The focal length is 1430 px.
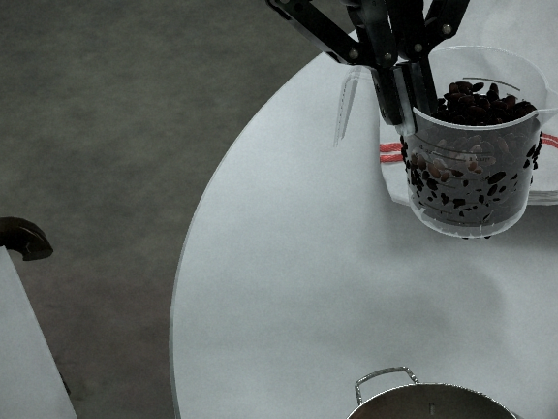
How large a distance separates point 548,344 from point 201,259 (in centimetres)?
22.2

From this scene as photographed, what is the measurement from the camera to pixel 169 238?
2.093 meters

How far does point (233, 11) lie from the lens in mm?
2589

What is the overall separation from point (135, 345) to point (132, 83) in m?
0.639

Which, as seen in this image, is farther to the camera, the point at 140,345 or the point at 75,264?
the point at 75,264

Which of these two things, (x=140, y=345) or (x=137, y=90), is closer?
(x=140, y=345)

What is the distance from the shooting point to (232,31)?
8.314 feet

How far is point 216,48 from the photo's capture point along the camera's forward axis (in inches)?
98.19

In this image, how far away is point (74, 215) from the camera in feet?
7.040

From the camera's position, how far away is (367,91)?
103.5 cm

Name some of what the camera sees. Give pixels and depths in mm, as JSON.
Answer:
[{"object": "clear measuring cup", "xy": [448, 146], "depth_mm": 767}]

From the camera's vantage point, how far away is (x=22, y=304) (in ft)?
3.585

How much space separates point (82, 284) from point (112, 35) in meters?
0.668

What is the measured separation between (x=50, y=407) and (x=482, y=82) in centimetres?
41.3

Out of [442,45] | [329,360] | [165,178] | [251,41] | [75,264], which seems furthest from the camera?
[251,41]

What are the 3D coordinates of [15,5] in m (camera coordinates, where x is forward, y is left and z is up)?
(2.646, 0.487, 0.377)

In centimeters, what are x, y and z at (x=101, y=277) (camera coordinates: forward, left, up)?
(203.1, 25.2, -9.7)

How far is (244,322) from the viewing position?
85.2 cm
